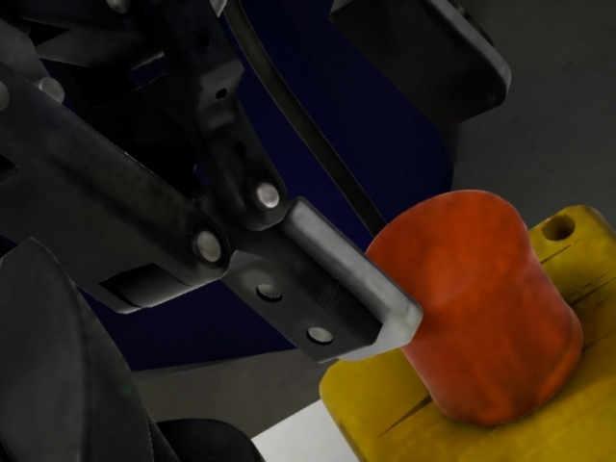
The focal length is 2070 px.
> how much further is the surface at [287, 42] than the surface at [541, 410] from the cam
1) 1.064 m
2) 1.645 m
1)
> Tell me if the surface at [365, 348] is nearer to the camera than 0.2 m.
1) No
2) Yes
1)
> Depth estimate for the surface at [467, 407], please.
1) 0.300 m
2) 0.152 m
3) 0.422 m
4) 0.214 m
3)
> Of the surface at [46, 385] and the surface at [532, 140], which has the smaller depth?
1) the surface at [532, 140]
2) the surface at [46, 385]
2)
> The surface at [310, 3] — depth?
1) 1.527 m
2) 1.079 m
1)
